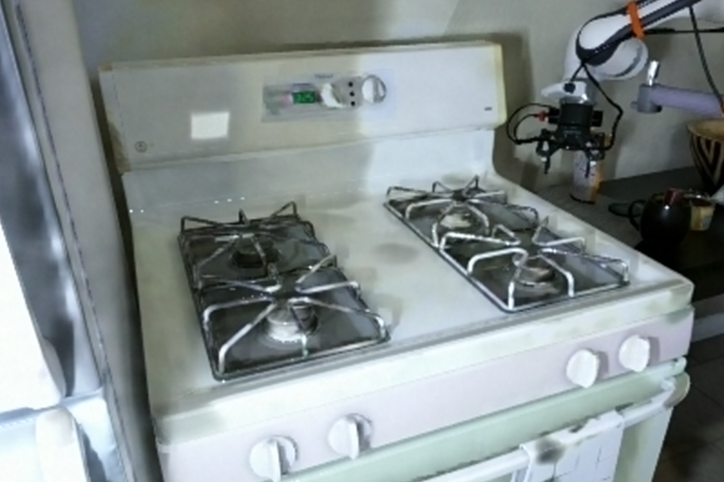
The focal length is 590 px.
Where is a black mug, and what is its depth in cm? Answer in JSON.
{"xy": [668, 229], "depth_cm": 131.2}
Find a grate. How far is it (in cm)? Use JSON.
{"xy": [326, 252], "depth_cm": 92.8}
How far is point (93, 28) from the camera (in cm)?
111.6
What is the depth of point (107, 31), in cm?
112.7
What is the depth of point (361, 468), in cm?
72.8
